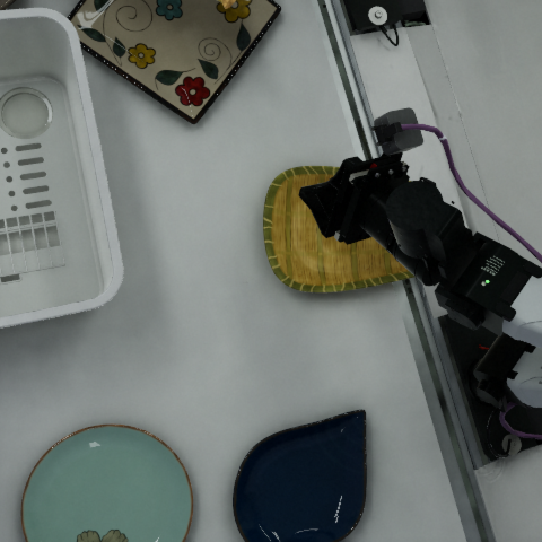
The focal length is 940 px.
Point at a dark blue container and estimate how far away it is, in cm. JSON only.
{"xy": [302, 494], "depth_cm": 119.5}
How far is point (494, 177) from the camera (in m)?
1.33
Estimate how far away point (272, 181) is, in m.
1.23
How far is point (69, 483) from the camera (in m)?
1.14
